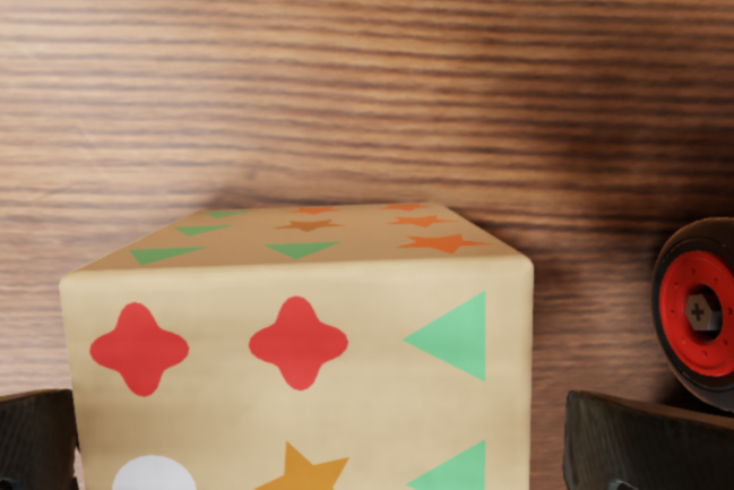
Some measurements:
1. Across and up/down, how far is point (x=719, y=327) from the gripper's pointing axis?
right by 6.7 cm / up by 1.2 cm
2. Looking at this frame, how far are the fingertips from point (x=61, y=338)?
6.4 cm
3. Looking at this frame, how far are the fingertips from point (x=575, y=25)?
8.6 cm
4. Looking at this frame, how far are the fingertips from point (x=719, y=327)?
6.9 cm
